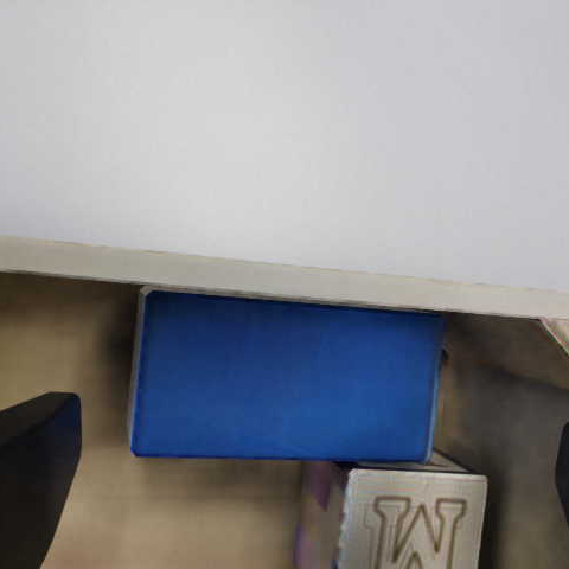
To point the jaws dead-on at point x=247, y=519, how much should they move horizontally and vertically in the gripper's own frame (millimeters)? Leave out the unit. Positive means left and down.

[15, 42]

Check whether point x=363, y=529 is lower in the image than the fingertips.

yes

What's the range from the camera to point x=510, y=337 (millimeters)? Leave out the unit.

132

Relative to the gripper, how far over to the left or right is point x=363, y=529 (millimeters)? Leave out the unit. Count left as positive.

-8

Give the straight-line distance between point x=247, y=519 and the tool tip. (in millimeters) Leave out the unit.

62

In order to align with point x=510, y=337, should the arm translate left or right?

right

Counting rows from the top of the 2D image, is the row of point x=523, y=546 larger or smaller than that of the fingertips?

larger

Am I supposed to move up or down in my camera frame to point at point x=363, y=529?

down

